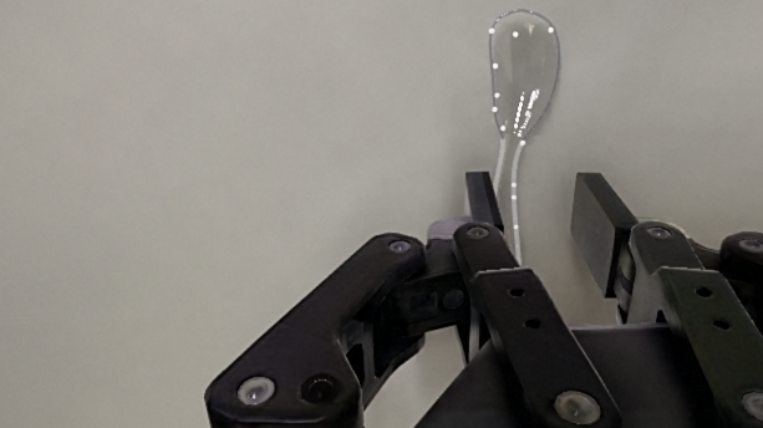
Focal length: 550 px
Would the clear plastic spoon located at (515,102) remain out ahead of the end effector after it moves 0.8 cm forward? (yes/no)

yes

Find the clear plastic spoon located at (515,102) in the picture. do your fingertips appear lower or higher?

In the picture, the fingertips appear lower than the clear plastic spoon located at (515,102).

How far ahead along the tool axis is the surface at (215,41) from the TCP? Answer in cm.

2.1 cm forward.

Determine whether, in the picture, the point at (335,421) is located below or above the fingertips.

In the picture, the point at (335,421) is below the fingertips.

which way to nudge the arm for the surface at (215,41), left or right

Going by the photo, left.

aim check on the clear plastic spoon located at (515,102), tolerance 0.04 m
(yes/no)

yes

